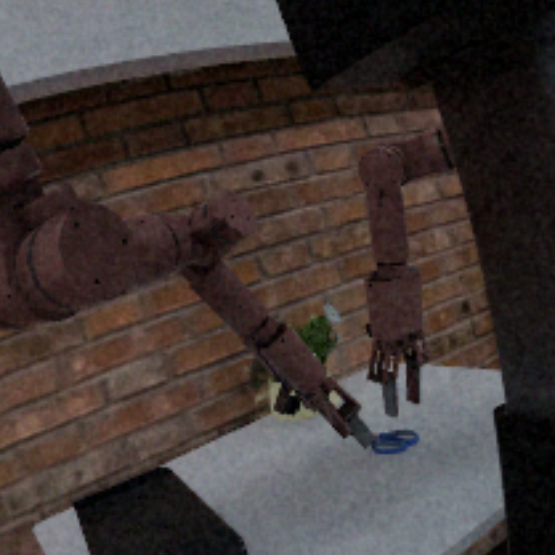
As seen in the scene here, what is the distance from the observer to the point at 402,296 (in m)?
0.76

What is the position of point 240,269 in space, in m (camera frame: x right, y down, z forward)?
(-0.071, -0.015, 1.132)

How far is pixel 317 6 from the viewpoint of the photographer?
372 mm

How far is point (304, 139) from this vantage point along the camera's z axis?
4.059ft

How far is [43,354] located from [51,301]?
63.7 cm

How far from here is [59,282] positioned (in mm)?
341

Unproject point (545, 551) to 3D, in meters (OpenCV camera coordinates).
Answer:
(0.228, 0.208, 0.410)

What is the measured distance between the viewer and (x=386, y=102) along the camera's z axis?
1364mm

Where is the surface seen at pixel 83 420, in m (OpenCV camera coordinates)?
(-0.337, 0.242, 0.956)

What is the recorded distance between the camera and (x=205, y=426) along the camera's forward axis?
3.500 feet

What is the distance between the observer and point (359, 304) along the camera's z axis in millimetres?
1268

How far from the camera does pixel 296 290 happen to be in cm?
119.0

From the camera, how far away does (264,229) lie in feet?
3.83
